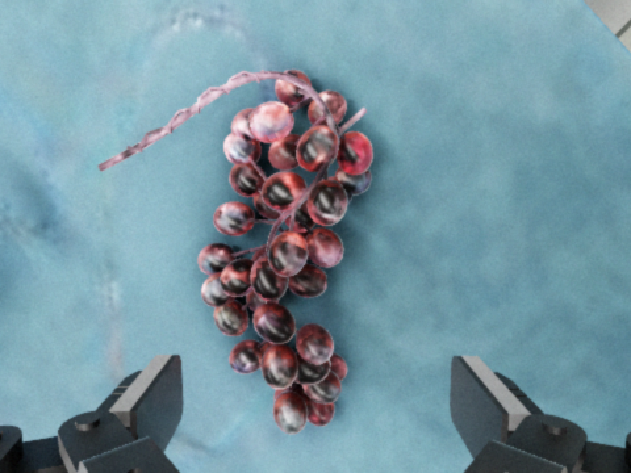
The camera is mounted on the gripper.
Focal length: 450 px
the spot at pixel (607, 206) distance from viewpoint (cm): 21.6
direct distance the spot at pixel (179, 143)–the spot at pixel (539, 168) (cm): 16.8
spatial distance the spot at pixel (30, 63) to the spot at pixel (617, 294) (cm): 29.8
